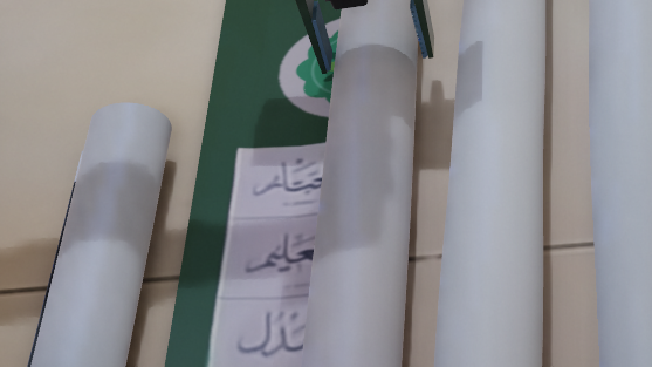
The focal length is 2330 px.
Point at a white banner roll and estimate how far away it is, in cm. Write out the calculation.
Pixel: (491, 273)
Edges: (451, 145), (542, 146)
Size in the image = √((542 − 451)² + (146 − 145)²) = 91 px
True size ≈ 6.0 cm
Depth = focal length × true size / size in the image = 2330 × 6.0 / 91 = 153.6 cm
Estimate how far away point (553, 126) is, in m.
1.595
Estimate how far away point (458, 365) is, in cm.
136.0
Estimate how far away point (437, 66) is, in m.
1.657
